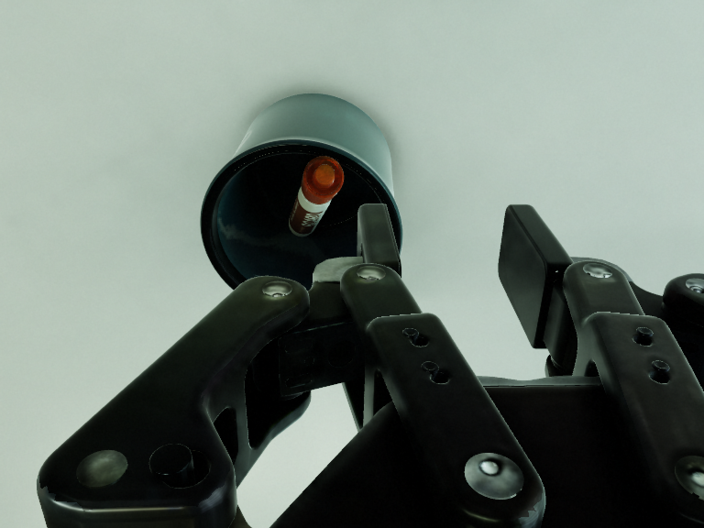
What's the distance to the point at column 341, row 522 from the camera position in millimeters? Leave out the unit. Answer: 73
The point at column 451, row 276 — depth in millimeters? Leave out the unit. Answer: 444
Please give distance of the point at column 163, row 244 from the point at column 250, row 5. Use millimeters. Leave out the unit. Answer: 174
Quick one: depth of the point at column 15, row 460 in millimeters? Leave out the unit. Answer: 563
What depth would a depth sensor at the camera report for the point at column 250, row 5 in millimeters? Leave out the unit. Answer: 353
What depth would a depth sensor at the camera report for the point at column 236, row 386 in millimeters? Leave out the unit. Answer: 100
